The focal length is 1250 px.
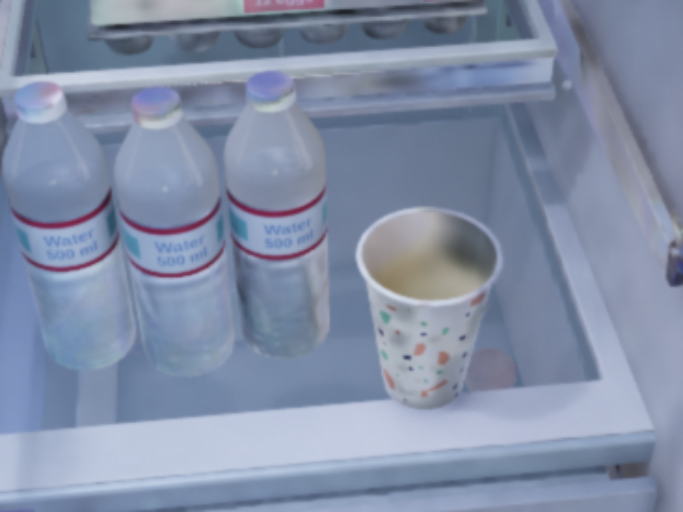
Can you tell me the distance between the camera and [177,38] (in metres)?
0.808

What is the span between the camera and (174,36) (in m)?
0.808

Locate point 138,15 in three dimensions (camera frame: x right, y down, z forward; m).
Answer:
(-0.126, -0.149, 0.787)

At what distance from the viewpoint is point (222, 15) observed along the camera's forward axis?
792mm

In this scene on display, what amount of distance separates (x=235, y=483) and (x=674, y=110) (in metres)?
0.347

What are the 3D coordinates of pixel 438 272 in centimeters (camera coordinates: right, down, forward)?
(6.3, 1.1, 81.2)

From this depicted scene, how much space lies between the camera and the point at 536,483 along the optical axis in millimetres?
806

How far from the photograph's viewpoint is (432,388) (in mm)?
793

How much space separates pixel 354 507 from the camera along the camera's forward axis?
0.788 metres

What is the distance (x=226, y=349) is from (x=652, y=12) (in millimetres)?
346

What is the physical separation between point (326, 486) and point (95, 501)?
145 millimetres

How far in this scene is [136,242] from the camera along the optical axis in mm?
763

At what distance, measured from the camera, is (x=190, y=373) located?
83.2 cm
